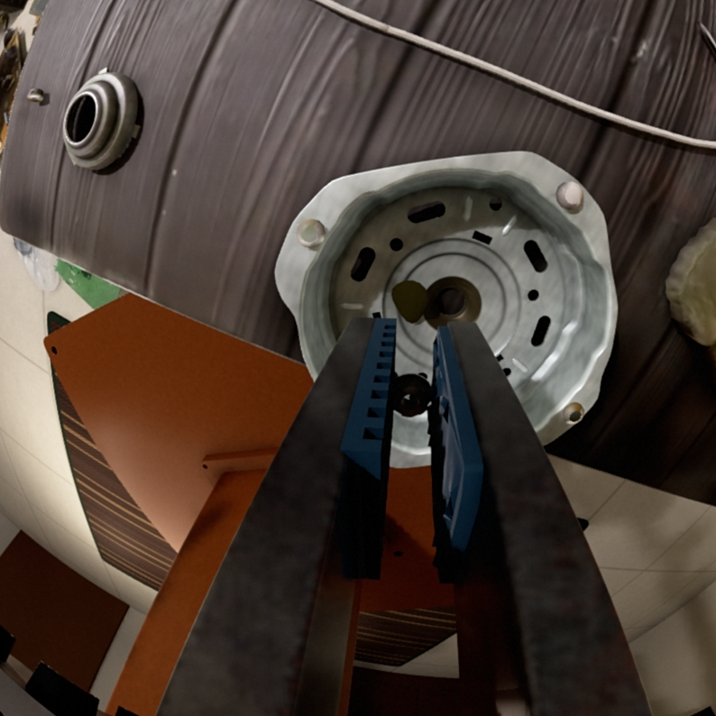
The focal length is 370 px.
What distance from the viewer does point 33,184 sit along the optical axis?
0.117m

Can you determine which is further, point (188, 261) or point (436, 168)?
point (188, 261)

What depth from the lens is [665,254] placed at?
9.8 cm

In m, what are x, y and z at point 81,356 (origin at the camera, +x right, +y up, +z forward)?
(-0.331, 0.001, 0.353)

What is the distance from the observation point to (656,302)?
10.6 cm

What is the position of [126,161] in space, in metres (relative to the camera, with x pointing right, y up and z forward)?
(-0.093, 0.076, 0.111)

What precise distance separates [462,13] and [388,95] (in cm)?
3.9

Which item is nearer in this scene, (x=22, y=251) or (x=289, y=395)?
(x=289, y=395)

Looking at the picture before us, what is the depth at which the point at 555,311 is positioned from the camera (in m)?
0.106

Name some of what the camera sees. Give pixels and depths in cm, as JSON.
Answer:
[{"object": "silver stepped ring", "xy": [104, 145], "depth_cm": 10.1}, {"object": "yellow handled brush", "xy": [711, 280], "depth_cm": 8.7}]

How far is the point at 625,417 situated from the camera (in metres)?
0.129

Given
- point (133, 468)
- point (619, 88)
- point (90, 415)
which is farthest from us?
point (133, 468)

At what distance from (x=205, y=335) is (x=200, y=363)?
32mm

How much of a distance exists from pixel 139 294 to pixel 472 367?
14.0 centimetres

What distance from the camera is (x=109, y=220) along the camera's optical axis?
0.122 meters

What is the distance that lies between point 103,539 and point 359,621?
100.8 centimetres

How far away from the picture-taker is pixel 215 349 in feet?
1.050

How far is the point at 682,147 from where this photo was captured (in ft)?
0.259
